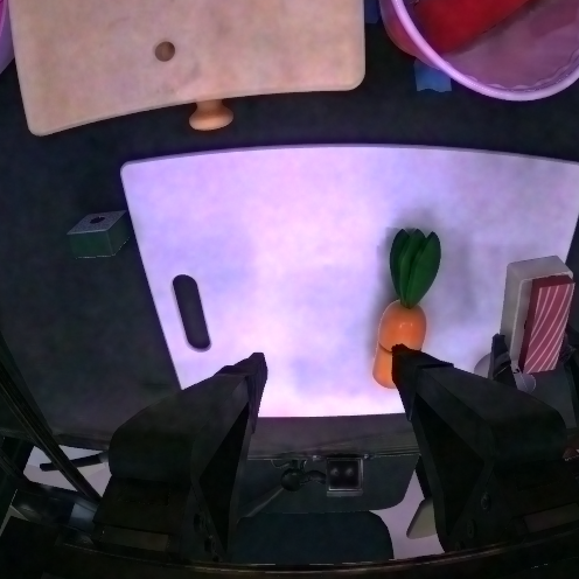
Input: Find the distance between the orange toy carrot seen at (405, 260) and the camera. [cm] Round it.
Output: 27
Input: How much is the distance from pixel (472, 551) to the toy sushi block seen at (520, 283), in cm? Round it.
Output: 17
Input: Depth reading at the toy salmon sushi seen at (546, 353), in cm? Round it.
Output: 20
